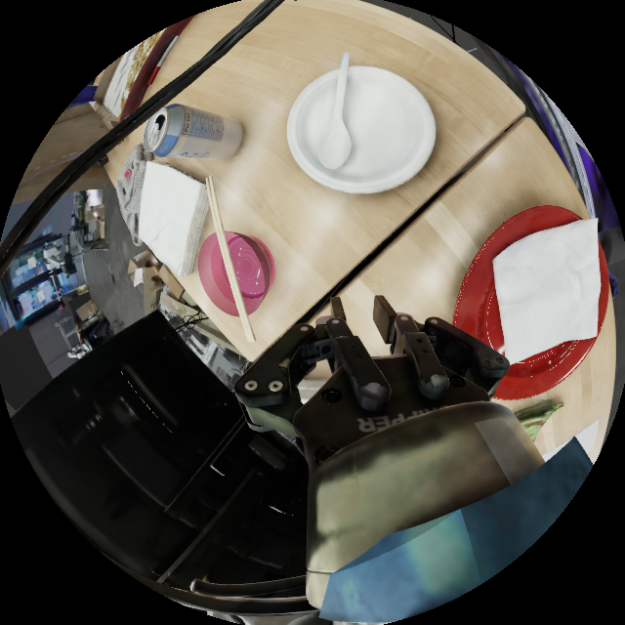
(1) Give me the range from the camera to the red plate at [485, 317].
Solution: 207 millimeters.
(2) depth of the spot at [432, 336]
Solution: 118 millimeters.
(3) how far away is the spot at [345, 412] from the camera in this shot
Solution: 72 millimeters.
